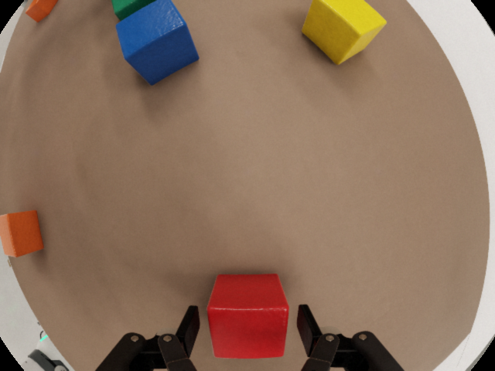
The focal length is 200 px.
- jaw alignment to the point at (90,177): 5.8 inches left, then 4.1 inches up
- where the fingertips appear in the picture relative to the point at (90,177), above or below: below
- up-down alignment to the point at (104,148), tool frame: 5.1 inches up
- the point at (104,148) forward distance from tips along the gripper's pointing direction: 0.5 inches
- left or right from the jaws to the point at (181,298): left
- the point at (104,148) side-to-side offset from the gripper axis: 5.1 inches left
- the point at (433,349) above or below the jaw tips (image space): below
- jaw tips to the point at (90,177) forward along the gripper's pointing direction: 0.5 inches
